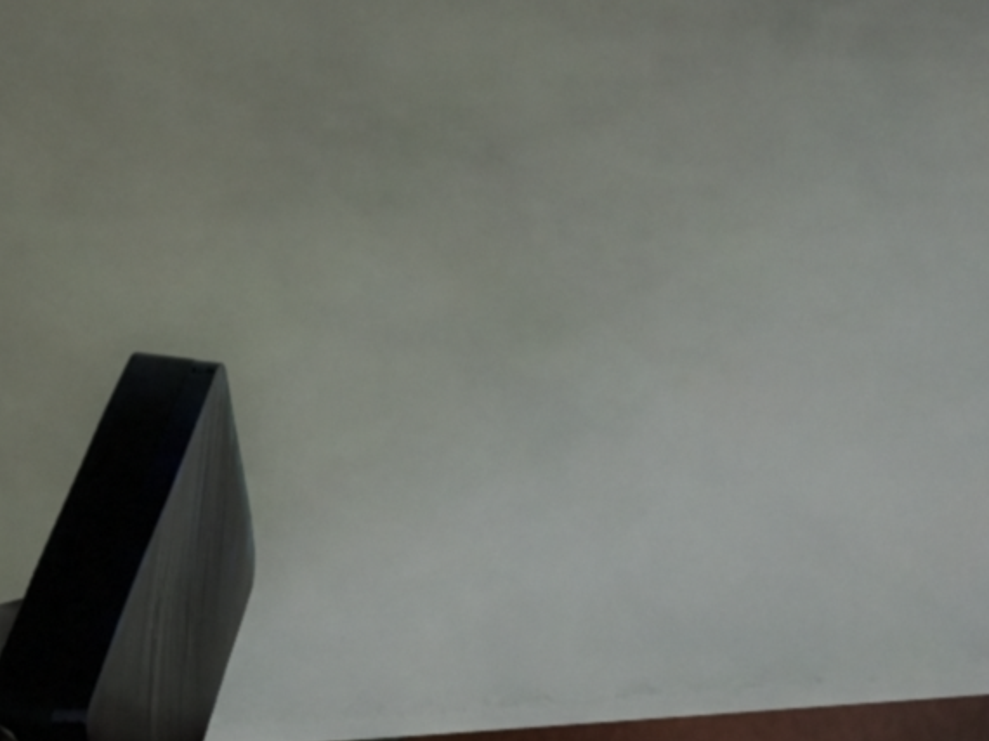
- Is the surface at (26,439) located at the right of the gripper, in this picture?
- No.
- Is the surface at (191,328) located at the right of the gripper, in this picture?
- No.
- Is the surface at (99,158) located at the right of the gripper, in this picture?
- No.
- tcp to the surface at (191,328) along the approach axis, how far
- 4 cm.
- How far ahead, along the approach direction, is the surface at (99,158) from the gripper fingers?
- 4 cm.
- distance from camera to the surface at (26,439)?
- 19 cm.
